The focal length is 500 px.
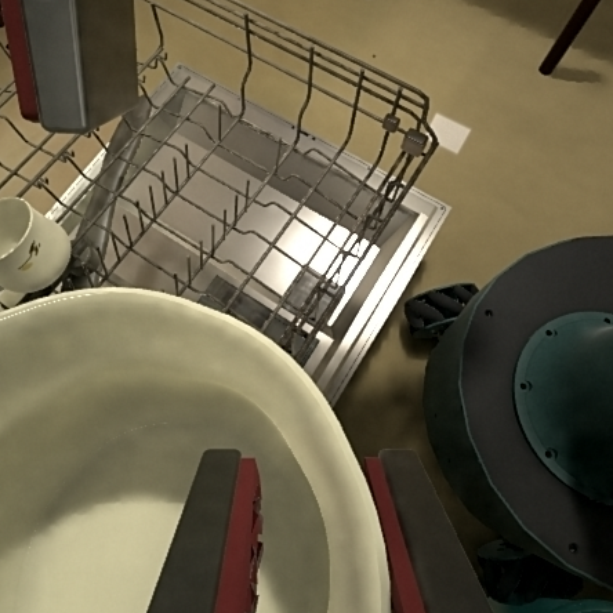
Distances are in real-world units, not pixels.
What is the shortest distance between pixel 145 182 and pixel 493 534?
2.831ft

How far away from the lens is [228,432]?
11.4 centimetres

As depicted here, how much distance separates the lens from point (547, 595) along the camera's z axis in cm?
76.3

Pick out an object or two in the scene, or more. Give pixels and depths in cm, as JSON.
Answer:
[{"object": "white cup", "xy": [33, 251], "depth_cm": 41.2}]

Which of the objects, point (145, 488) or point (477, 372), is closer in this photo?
point (145, 488)

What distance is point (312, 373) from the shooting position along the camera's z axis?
0.796 metres

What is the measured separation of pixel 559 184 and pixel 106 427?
1182 mm

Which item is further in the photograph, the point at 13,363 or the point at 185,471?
the point at 185,471

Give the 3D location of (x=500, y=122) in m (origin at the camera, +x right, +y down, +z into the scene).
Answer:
(0.446, -0.427, 1.129)

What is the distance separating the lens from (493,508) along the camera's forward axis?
0.721 meters

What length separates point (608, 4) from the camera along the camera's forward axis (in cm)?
123.7

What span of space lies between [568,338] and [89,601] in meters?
0.703

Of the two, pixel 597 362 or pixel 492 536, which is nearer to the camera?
pixel 597 362

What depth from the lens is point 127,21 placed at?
58 millimetres

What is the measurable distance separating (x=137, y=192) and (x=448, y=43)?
0.850 meters

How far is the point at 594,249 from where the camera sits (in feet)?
2.507

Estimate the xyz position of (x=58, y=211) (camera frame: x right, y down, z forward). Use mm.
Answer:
(-432, -166, 845)

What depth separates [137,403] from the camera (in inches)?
4.30
